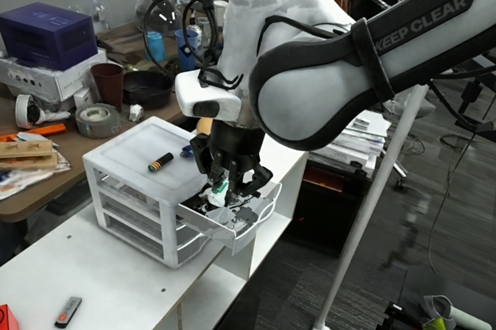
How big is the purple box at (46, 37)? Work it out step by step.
Real span ≈ 24.0 cm
Edge pixels: (6, 50), (92, 23)
Span in the image = √((92 − 6)² + (50 − 23)²) = 90 px
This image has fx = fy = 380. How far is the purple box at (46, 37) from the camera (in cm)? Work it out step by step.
Depth = focal length × real span / span in the image = 380 × 24.0 / 90 = 101.3 cm
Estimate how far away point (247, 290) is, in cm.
113.7
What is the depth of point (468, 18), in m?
0.267
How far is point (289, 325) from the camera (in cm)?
161.3
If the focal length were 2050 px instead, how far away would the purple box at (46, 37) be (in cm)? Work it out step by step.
Depth = focal length × real span / span in the image = 2050 × 24.0 / 90 = 546.7 cm
